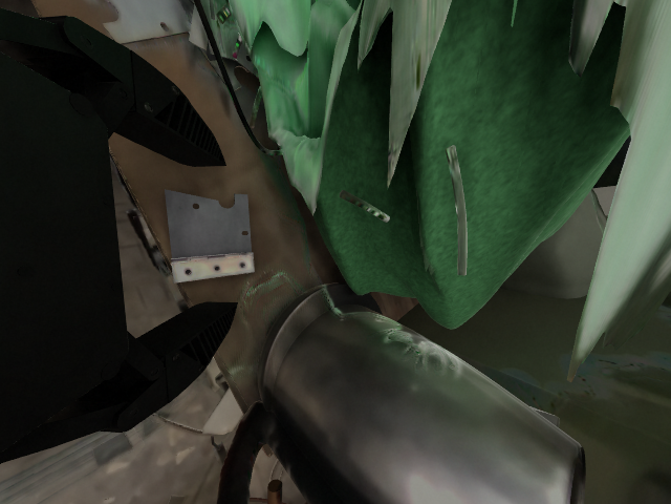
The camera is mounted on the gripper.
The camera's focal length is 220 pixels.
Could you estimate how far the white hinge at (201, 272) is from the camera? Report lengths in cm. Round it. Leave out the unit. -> 17
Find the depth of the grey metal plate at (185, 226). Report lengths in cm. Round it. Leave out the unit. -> 16
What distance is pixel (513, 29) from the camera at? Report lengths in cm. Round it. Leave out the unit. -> 7
